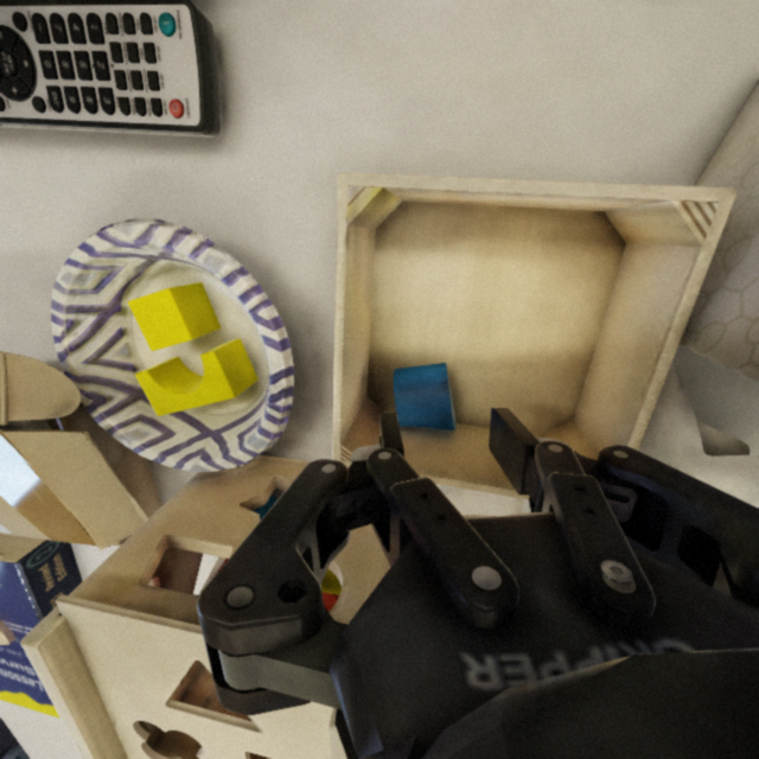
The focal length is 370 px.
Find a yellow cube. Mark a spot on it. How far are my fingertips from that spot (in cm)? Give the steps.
Where the fingertips would meet: pixel (442, 426), depth ≈ 17.2 cm
Yellow cube: pixel (180, 312), depth ≈ 20.6 cm
Ahead = object depth − fingertip depth = 20.6 − 17.2 = 3.4 cm
Right of the fingertips ≈ -13.9 cm
Down from the fingertips ≈ -5.9 cm
Distance = √(ahead² + right² + down²) = √(3.4² + (-13.9)² + (-5.9)²) = 15.5 cm
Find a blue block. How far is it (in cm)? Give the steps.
Position in the image: (425, 387)
Edge pixels: (419, 365), (427, 427)
Size in pixels = √((427 − 419)² + (427 − 365)²) = 63 px
Actual size ≈ 3.6 cm
Distance from the camera = focal length × actual size / size in pixels = 370 × 3.6 / 63 = 21.1 cm
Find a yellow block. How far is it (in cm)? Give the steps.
Position in the image: (225, 375)
Edge pixels: (146, 394), (251, 363)
Size in pixels = √((251 − 146)² + (394 − 363)²) = 109 px
Actual size ≈ 6.6 cm
Distance from the camera = focal length × actual size / size in pixels = 370 × 6.6 / 109 = 22.4 cm
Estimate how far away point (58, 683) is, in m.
0.157
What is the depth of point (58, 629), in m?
0.155
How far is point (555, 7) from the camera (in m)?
0.155
